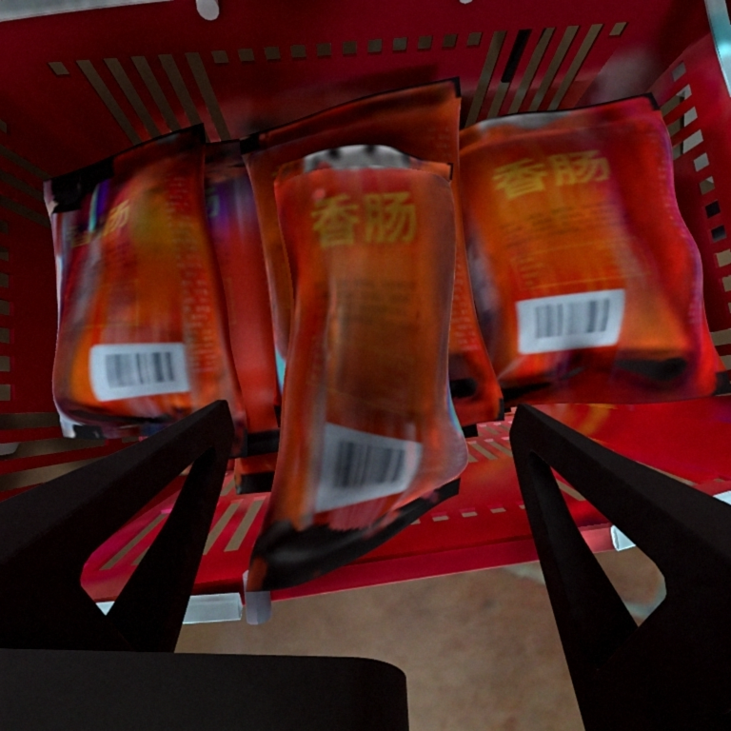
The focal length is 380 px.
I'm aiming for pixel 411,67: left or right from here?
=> Right.
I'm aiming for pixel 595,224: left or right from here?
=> Right.
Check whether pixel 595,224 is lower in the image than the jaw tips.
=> No.
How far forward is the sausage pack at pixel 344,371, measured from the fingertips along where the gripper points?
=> 1.0 cm.
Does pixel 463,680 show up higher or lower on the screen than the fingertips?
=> Lower.
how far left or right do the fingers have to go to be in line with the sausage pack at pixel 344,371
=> 0.9 cm left.
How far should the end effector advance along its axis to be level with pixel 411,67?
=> 17.2 cm.
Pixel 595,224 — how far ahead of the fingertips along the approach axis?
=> 8.4 cm.
